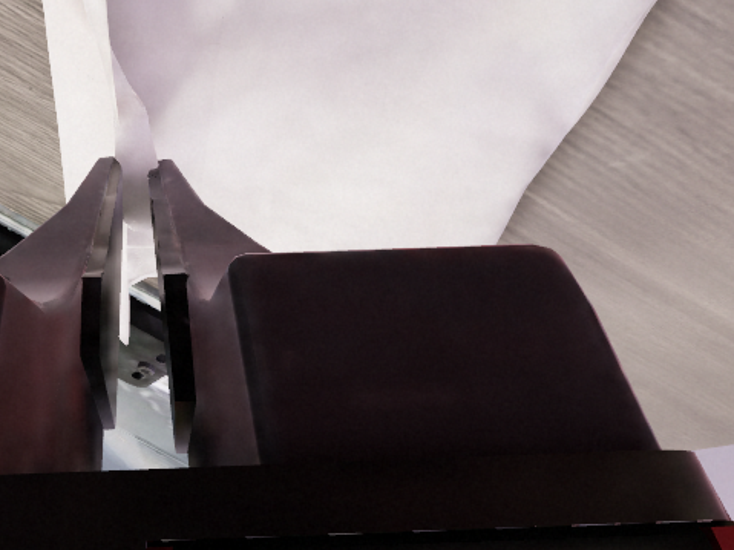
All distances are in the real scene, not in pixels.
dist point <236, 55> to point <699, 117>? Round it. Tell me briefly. It's about 11 cm.
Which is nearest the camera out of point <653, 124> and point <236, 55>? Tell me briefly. That would be point <236, 55>.
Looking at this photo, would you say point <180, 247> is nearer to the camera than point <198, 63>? Yes
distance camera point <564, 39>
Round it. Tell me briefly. It's about 15 cm away.
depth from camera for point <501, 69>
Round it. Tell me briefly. It's about 16 cm away.
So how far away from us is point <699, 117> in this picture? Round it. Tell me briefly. Somewhere near 18 cm.
